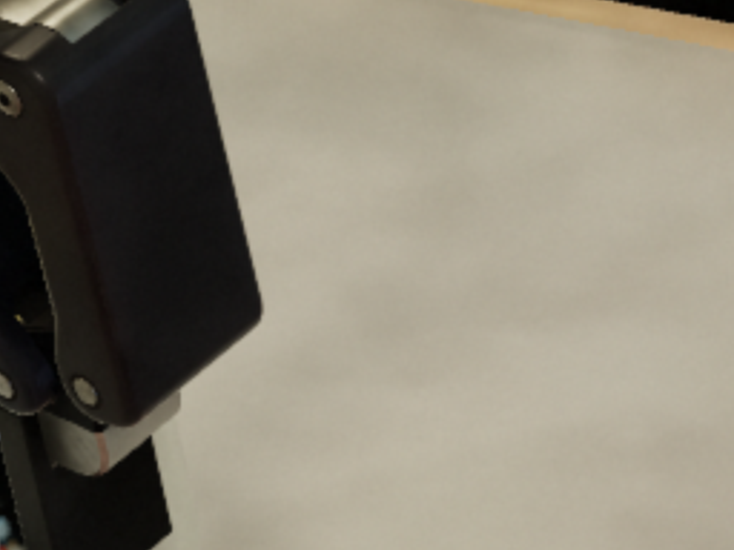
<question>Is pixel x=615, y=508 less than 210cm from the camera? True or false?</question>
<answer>true</answer>
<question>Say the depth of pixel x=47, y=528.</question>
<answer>72.1cm</answer>
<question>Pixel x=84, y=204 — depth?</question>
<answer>66.5cm</answer>
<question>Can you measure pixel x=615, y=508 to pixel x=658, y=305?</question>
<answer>5.5cm</answer>
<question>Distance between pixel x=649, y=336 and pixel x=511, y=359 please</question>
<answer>2.4cm</answer>
